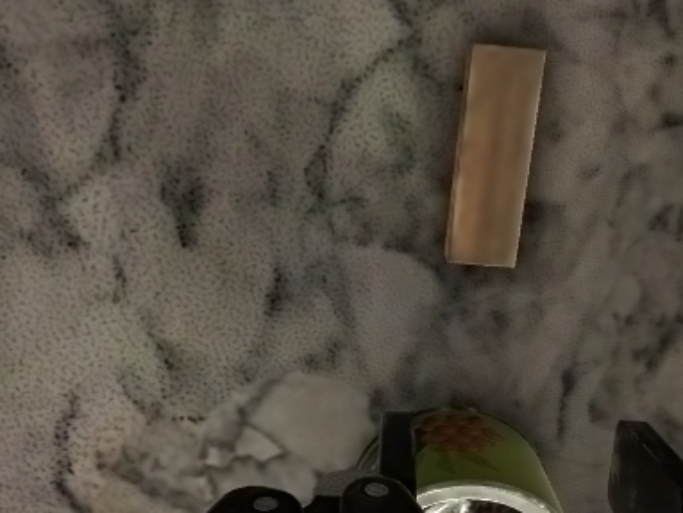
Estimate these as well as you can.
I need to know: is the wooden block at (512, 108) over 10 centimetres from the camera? yes
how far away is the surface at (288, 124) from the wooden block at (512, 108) approx. 8.0 centimetres
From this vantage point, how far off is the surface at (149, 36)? approx. 26.2 centimetres
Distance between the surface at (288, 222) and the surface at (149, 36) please approx. 8.1 centimetres
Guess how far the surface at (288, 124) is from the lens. approx. 26.6 centimetres
